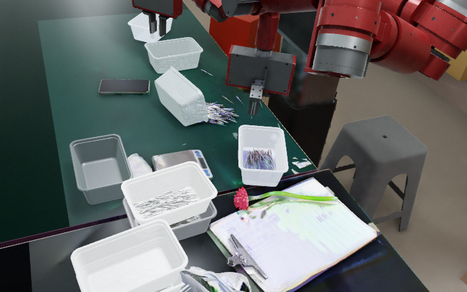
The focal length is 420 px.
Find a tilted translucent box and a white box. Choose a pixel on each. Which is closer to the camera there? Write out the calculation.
Tilted translucent box: pixel (171, 94), depth ≈ 113.5 cm
White box: pixel (158, 249), depth ≈ 80.0 cm
Comparison: 80.0 < 113.5
Closer to the camera: white box
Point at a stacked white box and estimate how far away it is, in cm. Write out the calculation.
Location: (160, 180)
Opposite edges: (130, 208), (212, 183)
Size in the image = √((212 − 130)² + (208 − 183)²) = 86 px
True size ≈ 16.9 cm
Depth = focal length × true size / size in the image = 420 × 16.9 / 86 = 82.5 cm
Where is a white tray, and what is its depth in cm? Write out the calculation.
Location: (262, 177)
Opposite edges: (238, 155), (286, 155)
Size in the image = 286 − 238 = 48 px
True size ≈ 11.7 cm
Depth = focal length × true size / size in the image = 420 × 11.7 / 48 = 102.4 cm
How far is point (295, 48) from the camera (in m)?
1.213
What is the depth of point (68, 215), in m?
0.900
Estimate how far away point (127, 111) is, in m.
1.206
